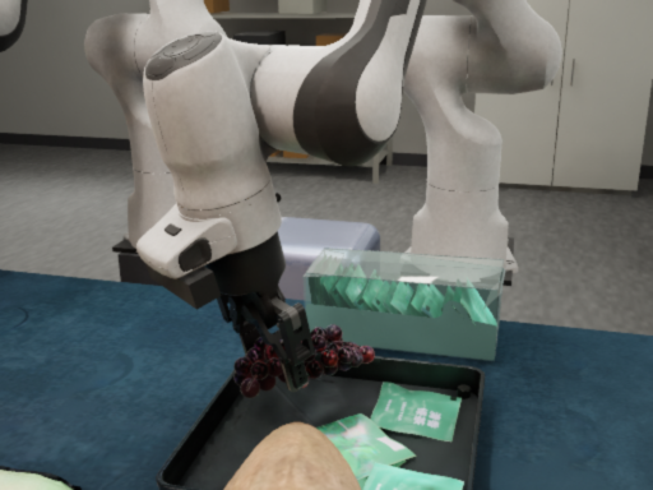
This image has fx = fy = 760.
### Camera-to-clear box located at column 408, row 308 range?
93.0 cm

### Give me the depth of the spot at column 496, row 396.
85.4 cm

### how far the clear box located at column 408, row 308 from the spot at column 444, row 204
26.9 cm

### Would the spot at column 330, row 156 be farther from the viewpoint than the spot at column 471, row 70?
no

